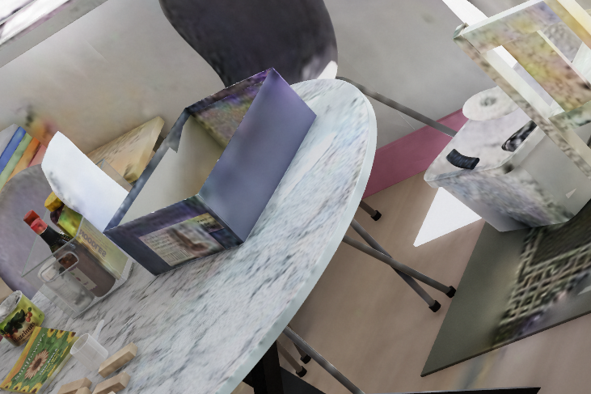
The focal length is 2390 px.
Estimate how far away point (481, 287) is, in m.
4.93
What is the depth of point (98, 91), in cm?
581.6
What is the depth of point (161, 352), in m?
3.85
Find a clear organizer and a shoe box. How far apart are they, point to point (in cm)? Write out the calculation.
Clear organizer: pixel (101, 275), depth: about 419.1 cm
Shoe box: pixel (197, 169), depth: about 420.9 cm
Offset in the image plane: about 25.1 cm
Depth offset = 420.9 - 419.1 = 1.8 cm
Straight-line distance = sqrt(offset in the image plane^2 + depth offset^2) = sqrt(25.1^2 + 1.8^2) = 25.2 cm
